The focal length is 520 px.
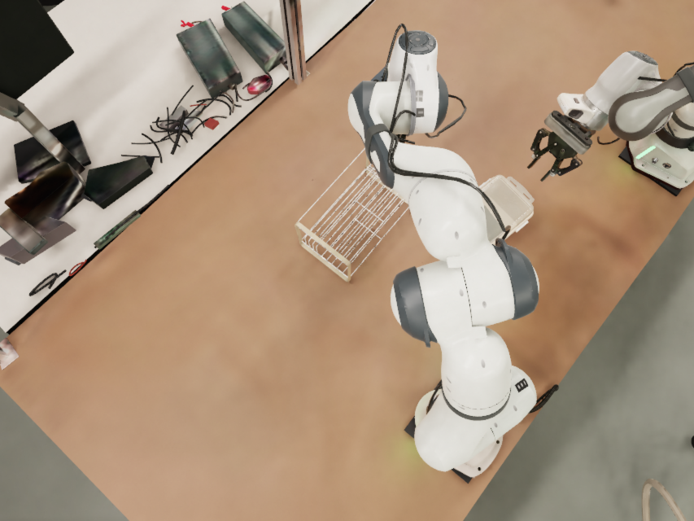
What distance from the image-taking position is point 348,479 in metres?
1.27

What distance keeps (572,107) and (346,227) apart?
0.64m

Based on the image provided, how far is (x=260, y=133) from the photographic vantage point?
1.57 metres

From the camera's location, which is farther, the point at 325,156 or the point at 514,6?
the point at 514,6

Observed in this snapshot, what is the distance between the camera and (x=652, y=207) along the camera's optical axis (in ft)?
4.97

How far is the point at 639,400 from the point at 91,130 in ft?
7.23

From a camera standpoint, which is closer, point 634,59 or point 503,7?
point 634,59

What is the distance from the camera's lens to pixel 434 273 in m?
0.75

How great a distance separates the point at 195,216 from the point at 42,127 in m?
0.42

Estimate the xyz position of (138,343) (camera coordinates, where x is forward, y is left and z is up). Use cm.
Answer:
(137.1, 54.5, -21.8)

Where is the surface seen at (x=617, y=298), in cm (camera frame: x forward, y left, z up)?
(142.8, -75.4, -10.5)

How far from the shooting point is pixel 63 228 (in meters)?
1.43

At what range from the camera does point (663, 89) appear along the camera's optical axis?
3.360ft

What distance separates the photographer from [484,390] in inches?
29.53

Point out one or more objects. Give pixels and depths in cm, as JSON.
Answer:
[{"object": "black block", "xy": [101, 179], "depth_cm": 148.1}, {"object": "power supply", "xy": [240, 16], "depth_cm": 164.1}]

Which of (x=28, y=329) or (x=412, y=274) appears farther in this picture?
(x=28, y=329)

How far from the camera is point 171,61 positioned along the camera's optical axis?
1651mm

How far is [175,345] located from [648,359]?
1.84 m
